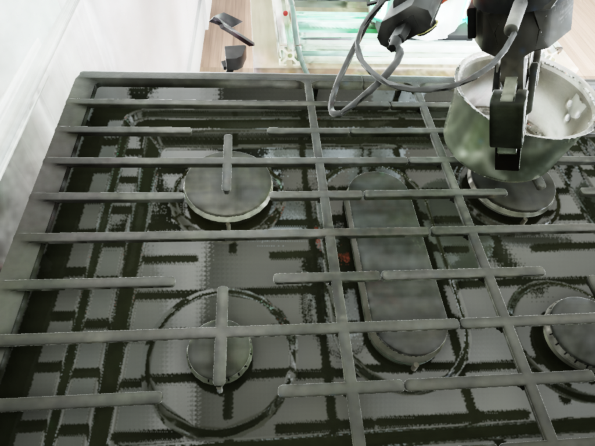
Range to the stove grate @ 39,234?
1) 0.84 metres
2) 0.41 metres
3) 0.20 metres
2
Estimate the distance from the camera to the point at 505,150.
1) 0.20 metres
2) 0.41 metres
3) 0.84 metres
2
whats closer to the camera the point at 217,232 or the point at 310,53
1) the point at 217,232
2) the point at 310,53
1
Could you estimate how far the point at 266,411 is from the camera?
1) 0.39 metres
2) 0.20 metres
1
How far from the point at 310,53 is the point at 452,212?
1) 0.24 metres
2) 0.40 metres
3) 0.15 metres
2
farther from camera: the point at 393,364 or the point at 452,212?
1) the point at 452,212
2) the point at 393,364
1
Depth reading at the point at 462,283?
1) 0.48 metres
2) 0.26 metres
1
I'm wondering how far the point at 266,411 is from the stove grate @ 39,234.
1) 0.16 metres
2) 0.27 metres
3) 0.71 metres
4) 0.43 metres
2
